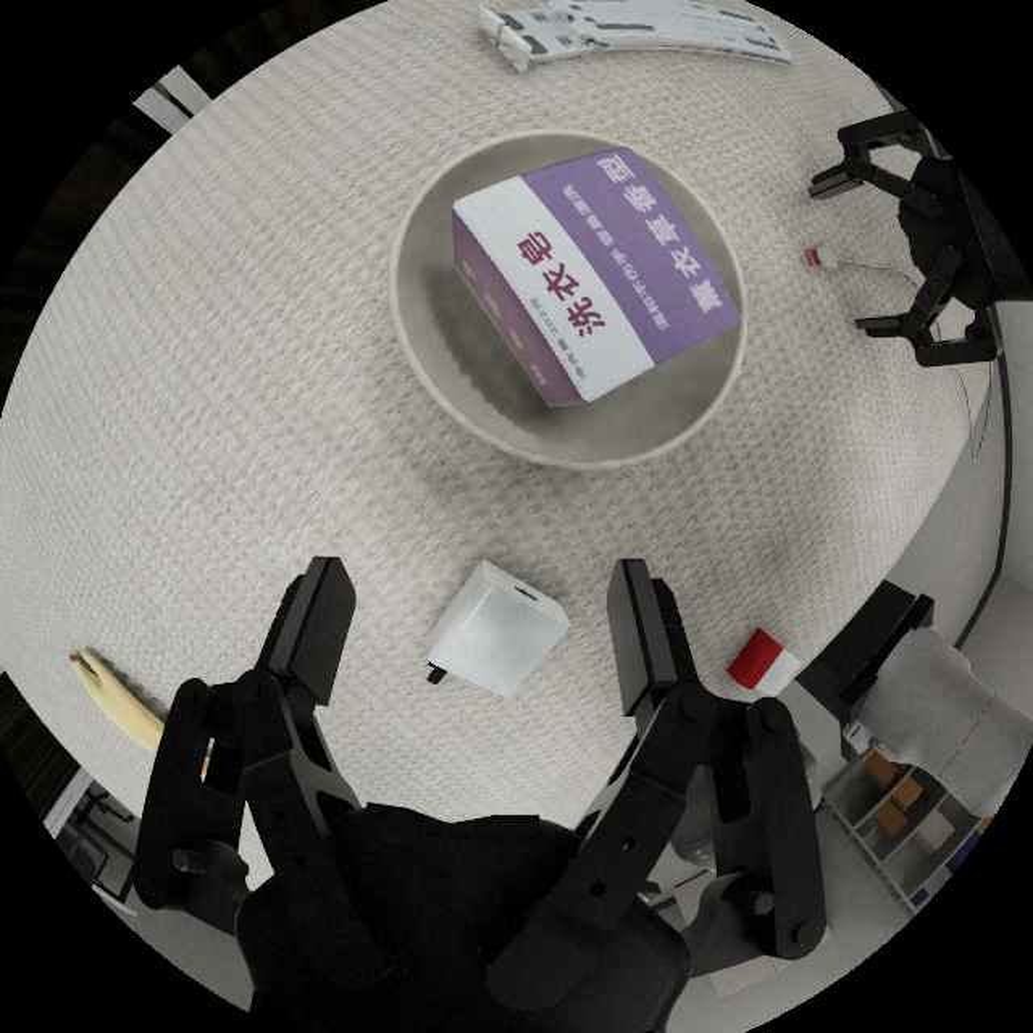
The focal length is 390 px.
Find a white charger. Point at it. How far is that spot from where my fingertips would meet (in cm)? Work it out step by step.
Where the fingertips would meet: at (475, 572), depth ≈ 10.9 cm
White charger: at (489, 617), depth ≈ 16.4 cm
Ahead = object depth - fingertip depth = 16.4 - 10.9 = 5.5 cm
Right of the fingertips ≈ 0.0 cm
Down from the fingertips ≈ 2.8 cm
Total distance = sqrt(ahead^2 + right^2 + down^2) = sqrt(5.5^2 + 0.0^2 + 2.8^2) = 6.2 cm
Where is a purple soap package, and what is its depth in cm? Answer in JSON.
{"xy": [572, 297], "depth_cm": 9.4}
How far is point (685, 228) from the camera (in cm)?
8.9
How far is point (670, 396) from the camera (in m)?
0.137
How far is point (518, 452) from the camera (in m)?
0.112
